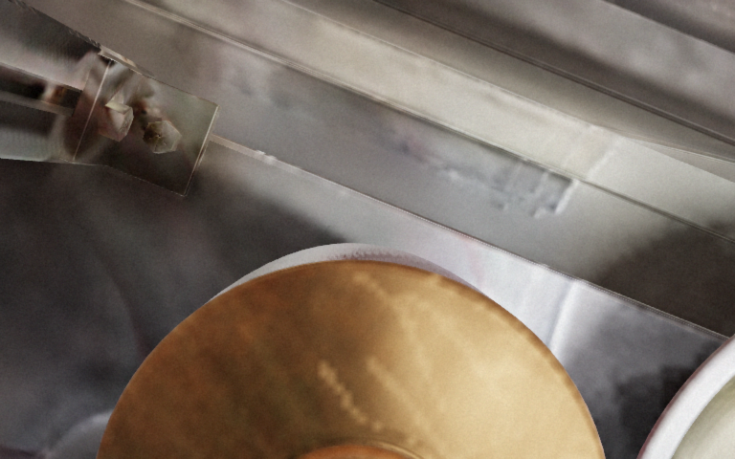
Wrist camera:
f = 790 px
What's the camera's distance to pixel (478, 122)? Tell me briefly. Close to 30.8 cm.
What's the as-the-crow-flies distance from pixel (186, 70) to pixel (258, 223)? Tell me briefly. 7.3 cm
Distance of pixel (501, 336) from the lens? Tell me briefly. Close to 11.6 cm.
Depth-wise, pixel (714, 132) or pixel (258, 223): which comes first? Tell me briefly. Looks like pixel (714, 132).
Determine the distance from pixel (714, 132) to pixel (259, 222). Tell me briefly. Straight line: 15.5 cm.
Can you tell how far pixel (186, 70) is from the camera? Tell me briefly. Roughly 31.1 cm from the viewpoint.
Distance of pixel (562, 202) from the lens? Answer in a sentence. The camera is 31.5 cm from pixel (562, 202).
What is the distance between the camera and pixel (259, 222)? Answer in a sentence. I'd estimate 28.6 cm.
